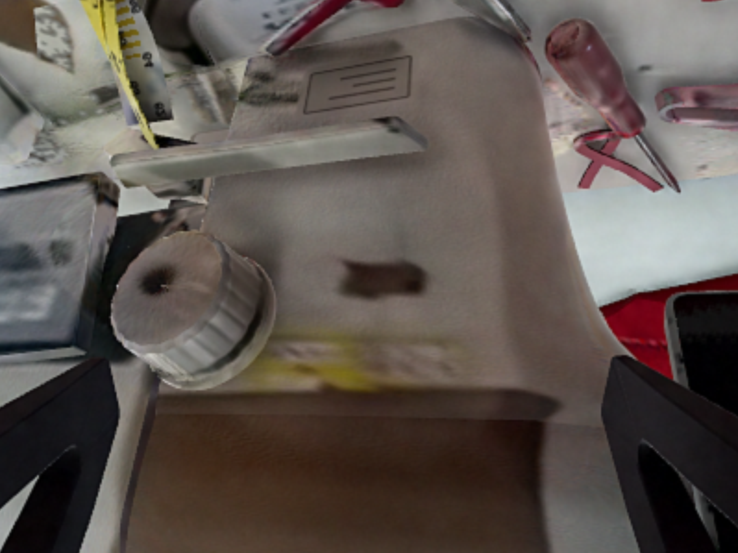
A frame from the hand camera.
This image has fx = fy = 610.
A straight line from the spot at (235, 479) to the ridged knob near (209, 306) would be 5.0 centimetres long.
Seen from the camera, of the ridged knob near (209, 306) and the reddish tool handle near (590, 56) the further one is the reddish tool handle.
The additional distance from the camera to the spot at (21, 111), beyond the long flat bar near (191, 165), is 9.0 centimetres.
